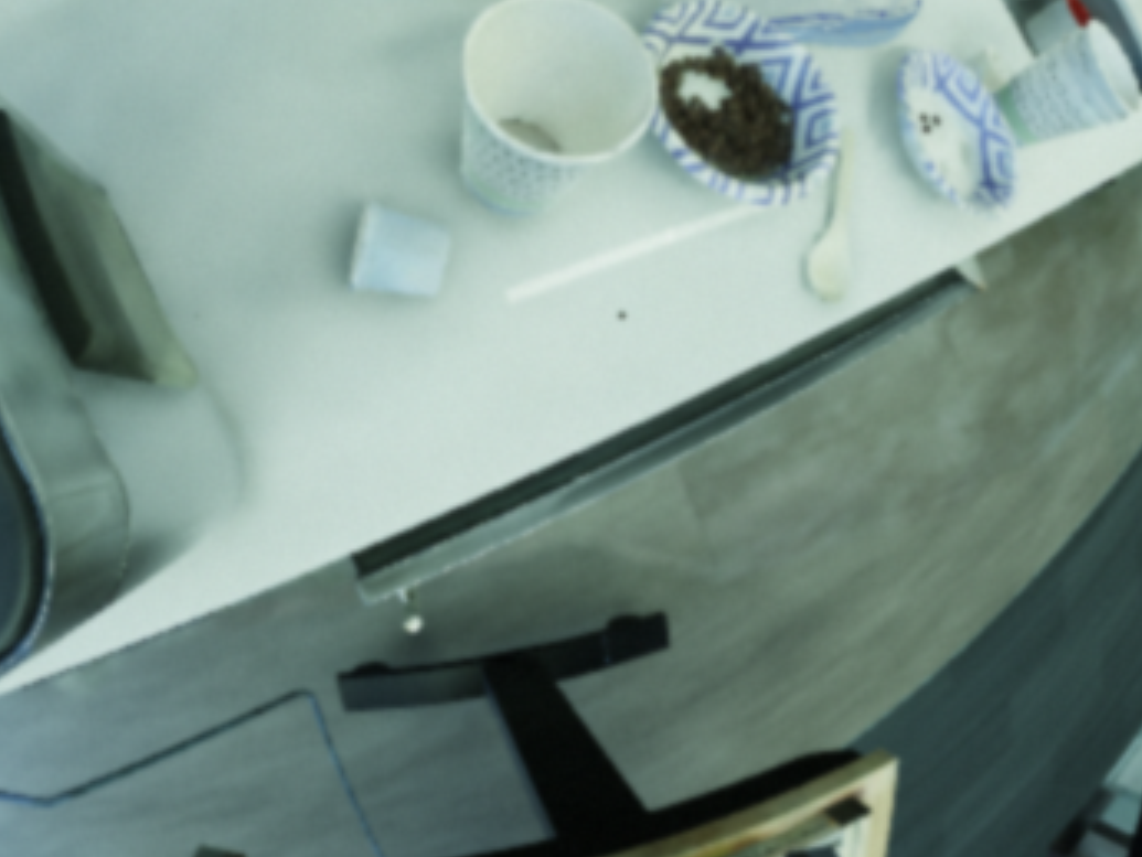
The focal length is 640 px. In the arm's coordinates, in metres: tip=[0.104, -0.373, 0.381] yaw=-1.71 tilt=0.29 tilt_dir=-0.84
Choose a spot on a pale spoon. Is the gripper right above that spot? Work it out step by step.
Pale spoon: pixel (835, 253)
Spot straight below the gripper: (423, 543)
Error right in the image ~ 0.271 m
Error up in the image ~ 0.193 m
Image right, in the arm's axes = (cos(yaw), sin(yaw)) = (cos(-1.71), sin(-1.71)) = (-0.139, -0.990)
Image up, in the arm's axes = (-sin(yaw), cos(yaw)) = (0.990, -0.139)
Move = error right * image right + error up * image up = 0.271 * (-0.139, -0.990) + 0.193 * (0.990, -0.139) = (0.153, -0.295) m
Target = tip + move = (0.104, -0.373) + (0.153, -0.295) = (0.257, -0.668) m
Length of the move = sqrt(0.153**2 + (-0.295)**2) = 0.332 m
Lined up (within 0.02 m)? 0.332 >= 0.02, so no
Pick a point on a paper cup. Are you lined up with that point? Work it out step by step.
Paper cup: pixel (561, 64)
Spot straight below the gripper: (423, 543)
Error right in the image ~ 0.059 m
Error up in the image ~ 0.260 m
Image right, in the arm's axes = (cos(yaw), sin(yaw)) = (cos(-1.71), sin(-1.71)) = (-0.139, -0.990)
Image up, in the arm's axes = (-sin(yaw), cos(yaw)) = (0.990, -0.139)
Move = error right * image right + error up * image up = 0.059 * (-0.139, -0.990) + 0.260 * (0.990, -0.139) = (0.249, -0.095) m
Target = tip + move = (0.104, -0.373) + (0.249, -0.095) = (0.353, -0.468) m
Length of the move = sqrt(0.249**2 + (-0.095)**2) = 0.267 m
Lined up (within 0.02 m)? 0.267 >= 0.02, so no
